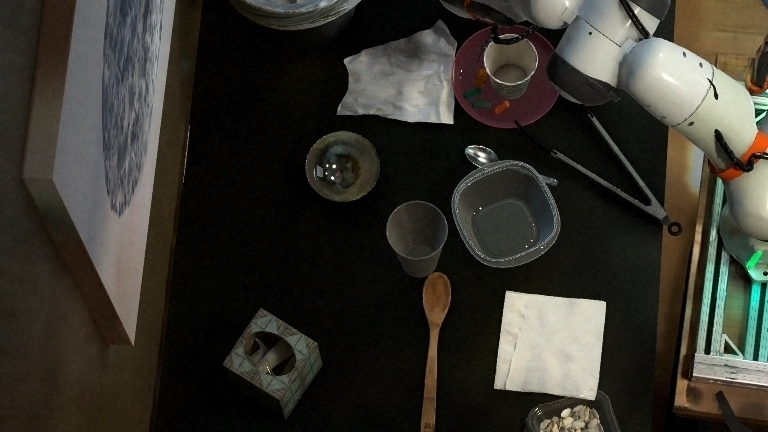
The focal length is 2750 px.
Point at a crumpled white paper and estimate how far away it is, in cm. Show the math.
Location: (394, 69)
Edge pixels: (347, 67), (451, 72)
Span in pixels = √((451 - 347)² + (72 - 67)²) = 104 px
Real span ≈ 17.8 cm
Depth = focal length · real span / span in pixels = 2750 · 17.8 / 104 = 470.7 cm
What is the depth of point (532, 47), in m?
4.509
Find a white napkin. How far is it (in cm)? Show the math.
Location: (565, 328)
Edge pixels: (500, 339), (601, 350)
Span in pixels = √((601 - 500)² + (350 - 339)²) = 102 px
Real span ≈ 16.6 cm
Depth = focal length · real span / span in pixels = 2750 · 16.6 / 102 = 447.5 cm
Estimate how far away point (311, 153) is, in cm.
454.2
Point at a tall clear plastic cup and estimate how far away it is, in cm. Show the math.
Location: (416, 250)
Edge pixels: (386, 227), (441, 247)
Span in pixels = √((441 - 386)² + (247 - 227)²) = 59 px
Real span ≈ 9.6 cm
Depth = focal length · real span / span in pixels = 2750 · 9.6 / 59 = 447.5 cm
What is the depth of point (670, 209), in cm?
530.4
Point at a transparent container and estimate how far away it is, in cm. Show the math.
Location: (508, 196)
Edge pixels: (482, 167), (528, 260)
Span in pixels = √((528 - 482)² + (260 - 167)²) = 104 px
Real span ≈ 17.6 cm
Depth = focal length · real span / span in pixels = 2750 · 17.6 / 104 = 465.4 cm
